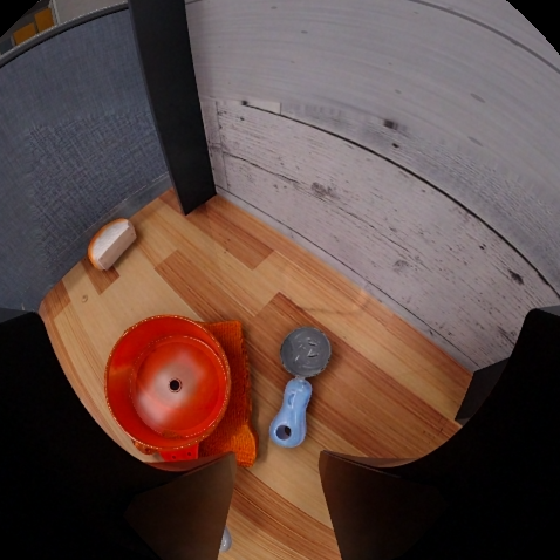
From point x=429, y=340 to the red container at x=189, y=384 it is 19.8 cm.
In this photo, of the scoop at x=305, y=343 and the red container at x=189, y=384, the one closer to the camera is the red container.
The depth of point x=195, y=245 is 23.4 cm.
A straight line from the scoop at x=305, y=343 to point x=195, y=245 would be 13.9 cm long.
